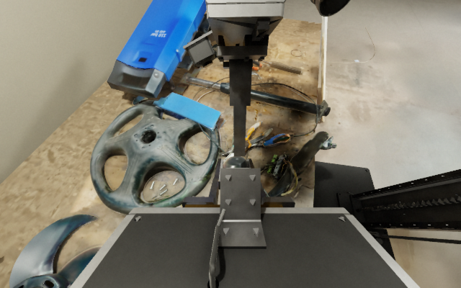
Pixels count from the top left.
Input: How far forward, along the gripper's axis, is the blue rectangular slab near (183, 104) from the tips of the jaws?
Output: ~356 millimeters.
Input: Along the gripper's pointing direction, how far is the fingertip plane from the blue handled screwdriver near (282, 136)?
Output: ~277 millimeters.
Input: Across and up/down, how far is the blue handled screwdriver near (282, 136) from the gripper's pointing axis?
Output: Right by 164 millimeters, down by 54 millimeters.
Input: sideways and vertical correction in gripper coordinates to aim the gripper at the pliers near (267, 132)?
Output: Right by 123 millimeters, down by 49 millimeters.
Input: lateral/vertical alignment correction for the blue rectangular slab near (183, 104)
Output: Left by 175 millimeters, up by 38 millimeters.
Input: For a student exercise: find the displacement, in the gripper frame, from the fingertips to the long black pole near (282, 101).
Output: Right by 190 millimeters, up by 47 millimeters, forward by 397 millimeters.
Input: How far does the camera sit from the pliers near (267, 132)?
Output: ~524 millimeters.
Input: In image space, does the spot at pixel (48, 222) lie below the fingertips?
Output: Yes.
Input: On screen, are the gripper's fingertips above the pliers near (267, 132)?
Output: No.
